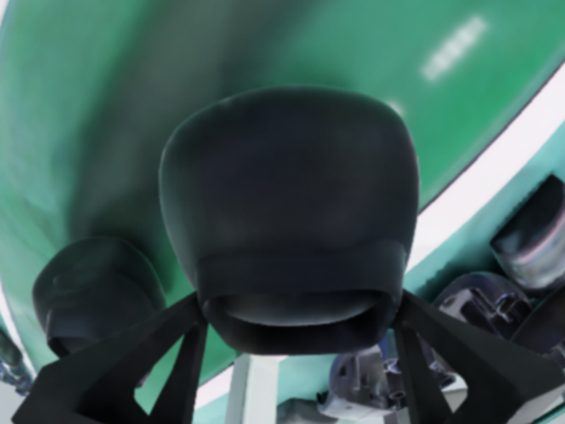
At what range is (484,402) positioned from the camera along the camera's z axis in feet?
0.133

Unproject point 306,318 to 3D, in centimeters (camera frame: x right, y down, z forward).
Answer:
(1.0, 4.4, 10.9)

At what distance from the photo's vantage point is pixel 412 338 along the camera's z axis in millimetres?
92

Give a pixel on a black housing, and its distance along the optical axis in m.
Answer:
(549, 328), 0.139 m

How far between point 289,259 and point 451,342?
0.182 ft

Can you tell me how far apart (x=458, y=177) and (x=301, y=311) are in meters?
0.154

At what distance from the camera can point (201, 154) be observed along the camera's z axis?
0.280 feet

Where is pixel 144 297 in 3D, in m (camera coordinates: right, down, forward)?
(-0.101, 0.060, 0.178)

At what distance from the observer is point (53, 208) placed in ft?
0.683

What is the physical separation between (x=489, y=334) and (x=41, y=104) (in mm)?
302

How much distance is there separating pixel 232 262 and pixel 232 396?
257 millimetres

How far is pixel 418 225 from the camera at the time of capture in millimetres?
195

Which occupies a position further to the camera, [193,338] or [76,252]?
[76,252]

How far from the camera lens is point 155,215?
0.207 meters

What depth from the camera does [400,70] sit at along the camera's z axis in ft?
0.474

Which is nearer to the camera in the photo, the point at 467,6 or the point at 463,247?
the point at 467,6

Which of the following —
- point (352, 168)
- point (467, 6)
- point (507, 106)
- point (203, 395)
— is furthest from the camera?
point (203, 395)

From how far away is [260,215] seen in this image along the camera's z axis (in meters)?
0.083
